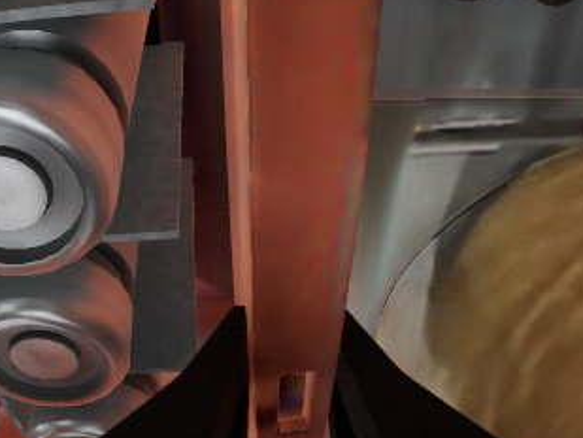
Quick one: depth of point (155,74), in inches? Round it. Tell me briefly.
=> From the viewpoint of this photo, point (155,74) is 5 inches away.
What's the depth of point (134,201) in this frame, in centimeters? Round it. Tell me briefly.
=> Point (134,201) lies at roughly 10 centimeters from the camera.
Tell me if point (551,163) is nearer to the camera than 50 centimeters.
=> Yes.
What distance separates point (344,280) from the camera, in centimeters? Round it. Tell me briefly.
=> Point (344,280) has a depth from the camera of 8 centimeters.
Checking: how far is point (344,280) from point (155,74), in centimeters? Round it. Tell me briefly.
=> The distance from point (344,280) to point (155,74) is 8 centimeters.
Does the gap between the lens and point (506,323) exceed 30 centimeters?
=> No.
